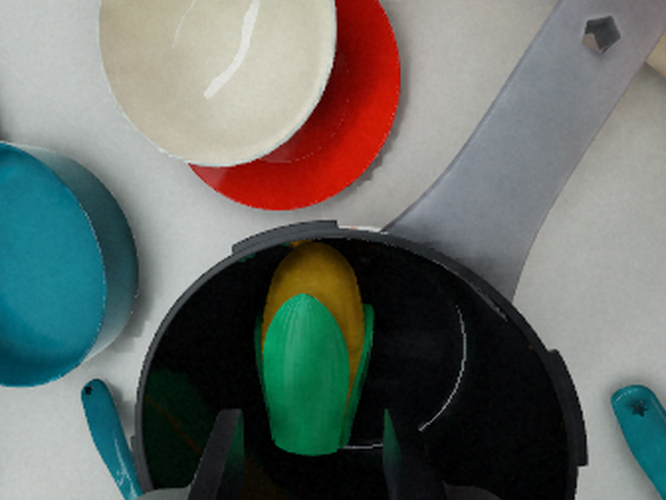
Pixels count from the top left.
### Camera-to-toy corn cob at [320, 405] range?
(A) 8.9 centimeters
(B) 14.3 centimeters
B

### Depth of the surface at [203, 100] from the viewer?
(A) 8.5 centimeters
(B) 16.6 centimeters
B

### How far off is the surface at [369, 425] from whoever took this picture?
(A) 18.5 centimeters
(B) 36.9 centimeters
A

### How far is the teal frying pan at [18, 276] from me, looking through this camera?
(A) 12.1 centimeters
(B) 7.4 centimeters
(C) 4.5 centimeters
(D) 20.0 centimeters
D

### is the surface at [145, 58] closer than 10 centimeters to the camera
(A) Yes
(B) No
B

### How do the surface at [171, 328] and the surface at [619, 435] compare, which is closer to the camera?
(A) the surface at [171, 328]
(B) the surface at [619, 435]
A

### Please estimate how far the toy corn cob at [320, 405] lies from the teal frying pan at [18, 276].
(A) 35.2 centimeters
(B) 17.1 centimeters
B

